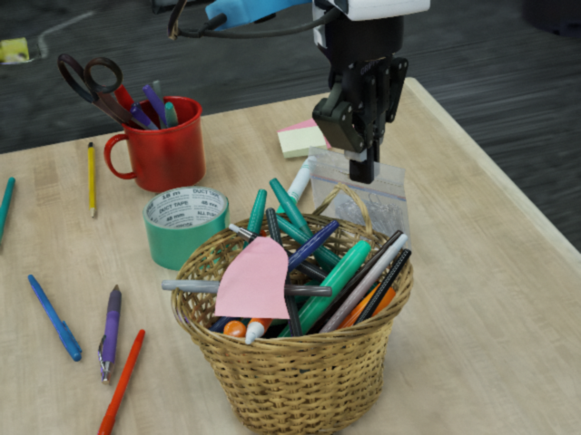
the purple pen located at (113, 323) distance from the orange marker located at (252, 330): 249 mm
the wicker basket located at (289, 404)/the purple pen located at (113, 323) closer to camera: The wicker basket
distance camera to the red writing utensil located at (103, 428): 826 mm
